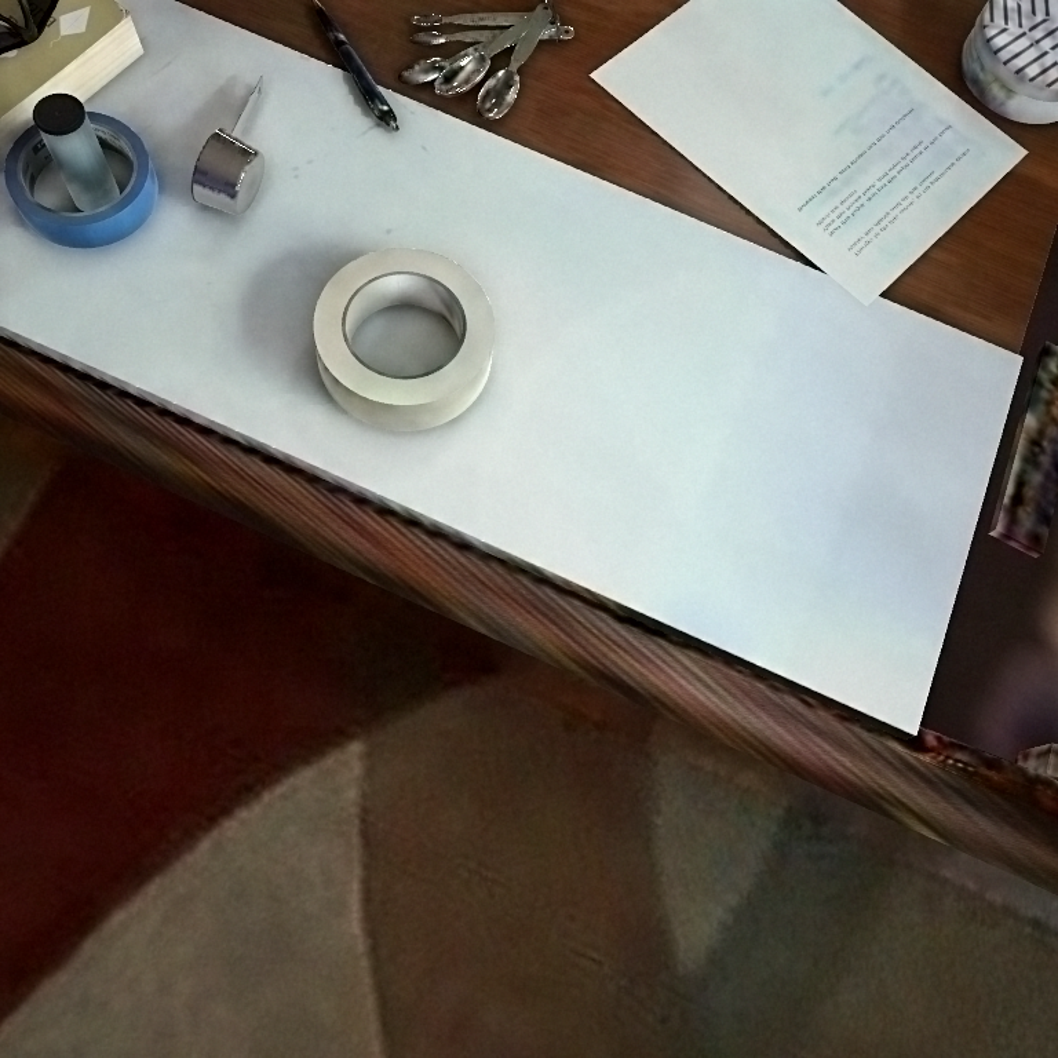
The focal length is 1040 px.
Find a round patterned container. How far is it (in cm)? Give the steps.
Pixel: (1043, 115)
Endpoints: (960, 50), (1044, 123)
Size in pixels = √((1044 - 960)² + (123 - 50)²) = 111 px
Real size ≈ 8.9 cm
Depth = focal length × real size / size in pixels = 1040 × 8.9 / 111 = 83.4 cm
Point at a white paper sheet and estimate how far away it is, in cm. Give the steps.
Pixel: (801, 115)
Endpoints: (679, 8), (947, 229)
Size in pixels = √((947 - 679)² + (229 - 8)²) = 347 px
Real size ≈ 27.7 cm
Depth = focal length × real size / size in pixels = 1040 × 27.7 / 347 = 83.0 cm
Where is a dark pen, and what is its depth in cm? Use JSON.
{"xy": [362, 83], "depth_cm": 76.7}
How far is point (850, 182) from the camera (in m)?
0.792
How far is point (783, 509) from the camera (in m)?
0.690
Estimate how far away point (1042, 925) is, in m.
1.015
